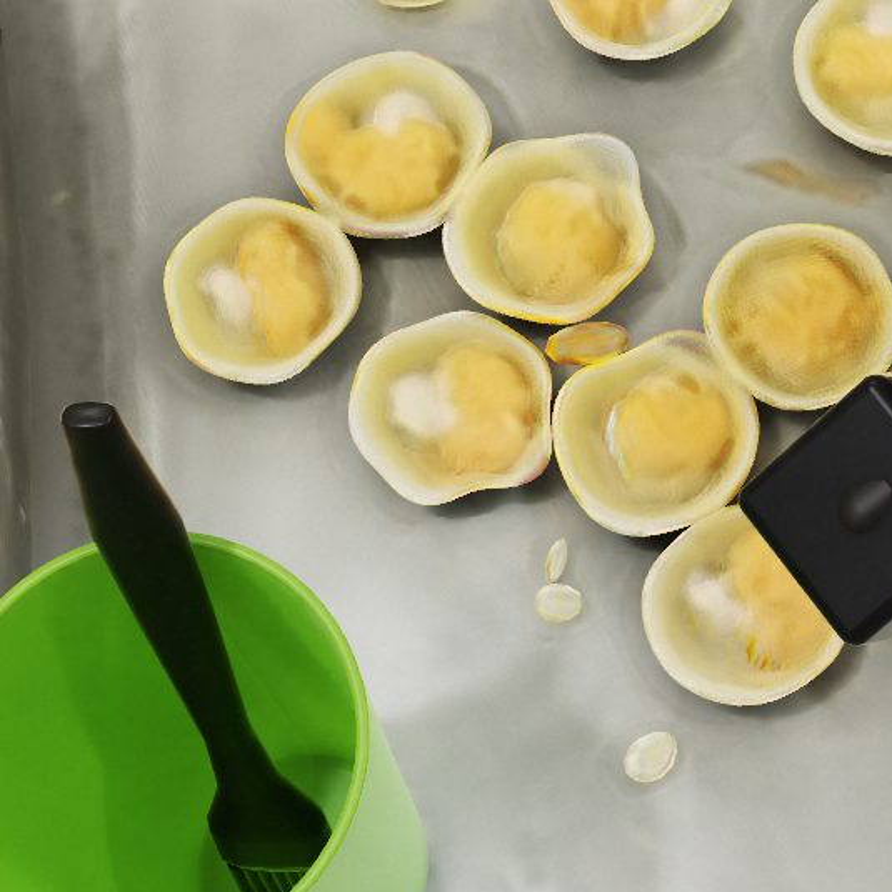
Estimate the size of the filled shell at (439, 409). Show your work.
True size ~ 5.4 cm
Edges: (350, 431), (551, 382)
Size in pixels = sqrt((551 - 350)**2 + (431 - 382)**2) = 207 px
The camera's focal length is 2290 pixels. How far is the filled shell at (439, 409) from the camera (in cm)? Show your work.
Distance from the camera = focal length * true size / size in pixels = 2290 * 5.4 / 207 = 59.7 cm
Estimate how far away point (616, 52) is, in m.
0.622
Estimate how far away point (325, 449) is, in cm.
61.5
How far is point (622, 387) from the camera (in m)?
0.604
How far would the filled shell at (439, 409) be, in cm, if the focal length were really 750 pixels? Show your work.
Distance from the camera = focal length * true size / size in pixels = 750 * 5.4 / 207 = 19.6 cm
